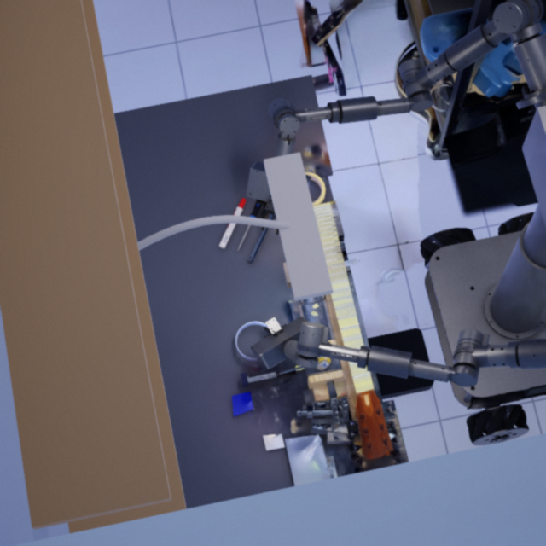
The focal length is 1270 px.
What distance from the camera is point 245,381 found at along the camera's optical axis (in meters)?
3.18

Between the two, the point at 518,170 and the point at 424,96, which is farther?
the point at 518,170

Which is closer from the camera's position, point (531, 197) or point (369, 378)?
point (369, 378)

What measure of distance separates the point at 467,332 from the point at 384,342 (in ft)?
3.79

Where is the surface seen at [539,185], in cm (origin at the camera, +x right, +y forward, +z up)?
(62.5, 298.4, 20.5)

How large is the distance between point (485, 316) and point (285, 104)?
1.07m

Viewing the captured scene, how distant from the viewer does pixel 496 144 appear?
3818 mm

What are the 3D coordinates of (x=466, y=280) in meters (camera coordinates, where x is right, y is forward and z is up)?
(0.589, 3.882, -0.022)

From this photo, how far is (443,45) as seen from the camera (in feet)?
12.62

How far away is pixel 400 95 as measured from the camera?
4.39m

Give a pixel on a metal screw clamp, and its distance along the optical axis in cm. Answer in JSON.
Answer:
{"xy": [328, 408], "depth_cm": 315.7}

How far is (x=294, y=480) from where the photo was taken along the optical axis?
10.208ft

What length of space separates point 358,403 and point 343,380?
100 millimetres

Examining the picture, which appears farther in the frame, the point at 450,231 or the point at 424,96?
the point at 450,231

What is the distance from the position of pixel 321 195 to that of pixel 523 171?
0.91 metres

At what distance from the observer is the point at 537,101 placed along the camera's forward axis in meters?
2.93

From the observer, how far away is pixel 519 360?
2.83 metres

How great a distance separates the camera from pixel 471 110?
4.23m
